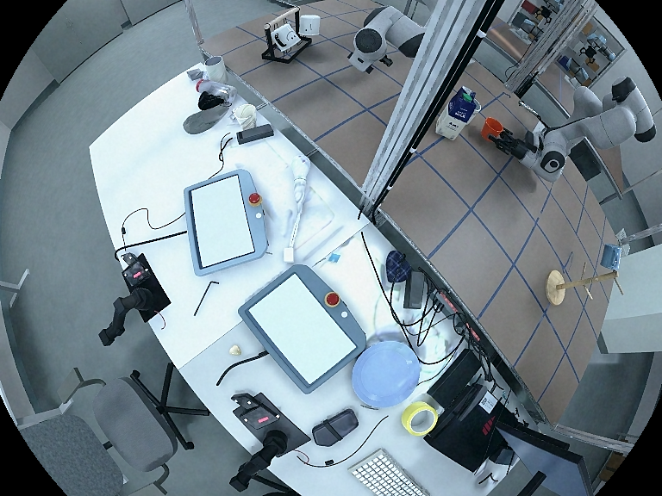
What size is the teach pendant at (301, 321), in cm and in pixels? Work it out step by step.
Actual size ≈ 29.5 cm
Edge pixels: (270, 282), (340, 370)
Size in the image = √((340 - 270)² + (370 - 282)²) = 112 px
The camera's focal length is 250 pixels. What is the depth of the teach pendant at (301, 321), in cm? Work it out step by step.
Distance = focal length · actual size / size in the image = 250 · 29.5 / 112 = 65.8 cm
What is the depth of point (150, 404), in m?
0.783
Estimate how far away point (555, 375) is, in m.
0.584
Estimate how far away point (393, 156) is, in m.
0.476
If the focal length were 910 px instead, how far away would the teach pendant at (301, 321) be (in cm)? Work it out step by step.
Distance = focal length · actual size / size in the image = 910 · 29.5 / 112 = 239.7 cm
